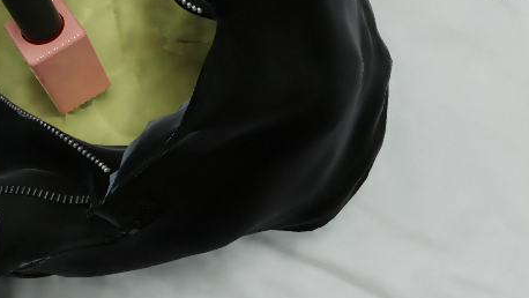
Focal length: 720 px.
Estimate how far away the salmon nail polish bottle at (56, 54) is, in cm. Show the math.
True size ≈ 2.7 cm
Endpoints: (32, 71), (87, 34)
Size in the image = √((87 - 32)² + (71 - 34)²) = 66 px
Distance from the camera = focal length · true size / size in the image = 720 · 2.7 / 66 = 29.5 cm
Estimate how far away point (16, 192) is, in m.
0.261
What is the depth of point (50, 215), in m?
0.254
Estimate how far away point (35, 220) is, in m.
0.247
